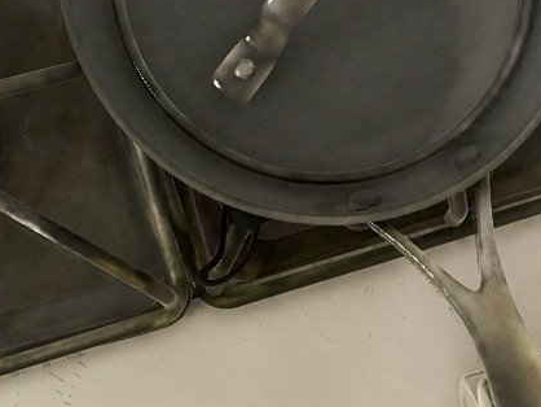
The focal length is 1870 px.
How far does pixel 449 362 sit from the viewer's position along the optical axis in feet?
2.57

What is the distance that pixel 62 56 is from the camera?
0.81m

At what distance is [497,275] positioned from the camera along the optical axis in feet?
2.26

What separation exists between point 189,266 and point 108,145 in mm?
67

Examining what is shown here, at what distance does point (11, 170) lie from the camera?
0.81 m

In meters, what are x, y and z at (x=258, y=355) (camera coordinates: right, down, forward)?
(-0.005, 0.063, 0.778)

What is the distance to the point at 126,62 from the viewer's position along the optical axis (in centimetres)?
73.2

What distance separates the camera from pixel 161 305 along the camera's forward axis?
30.70 inches

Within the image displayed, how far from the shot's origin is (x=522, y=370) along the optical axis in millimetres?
673

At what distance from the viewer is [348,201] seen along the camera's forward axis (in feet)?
2.37

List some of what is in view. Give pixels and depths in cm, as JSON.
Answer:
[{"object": "lid", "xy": [302, 22], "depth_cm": 72.7}]

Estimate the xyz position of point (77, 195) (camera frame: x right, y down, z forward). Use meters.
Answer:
(-0.083, -0.004, 0.805)
